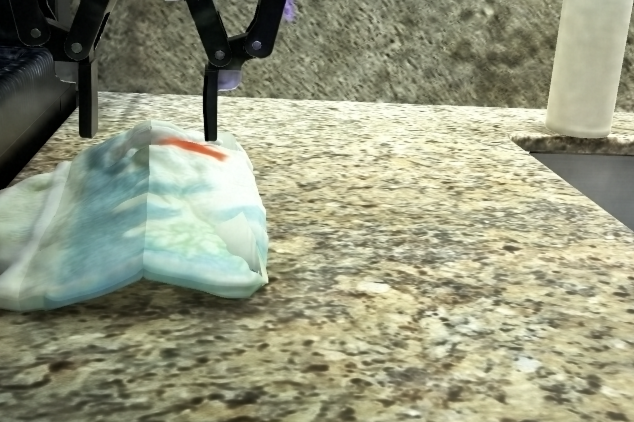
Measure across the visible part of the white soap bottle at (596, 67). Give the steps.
Real size ~ 6.1 cm
Opposite edges: (554, 61), (620, 71)
Size in the image = sqrt((620 - 554)**2 + (71 - 61)**2) = 67 px
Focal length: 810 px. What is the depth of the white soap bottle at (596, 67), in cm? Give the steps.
Depth = focal length * real size / size in the image = 810 * 6.1 / 67 = 73.7 cm
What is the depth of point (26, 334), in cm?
33.5
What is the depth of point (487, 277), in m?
0.426
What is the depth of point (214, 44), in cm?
39.9
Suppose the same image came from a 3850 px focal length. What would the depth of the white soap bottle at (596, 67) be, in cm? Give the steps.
Depth = focal length * real size / size in the image = 3850 * 6.1 / 67 = 350.5 cm
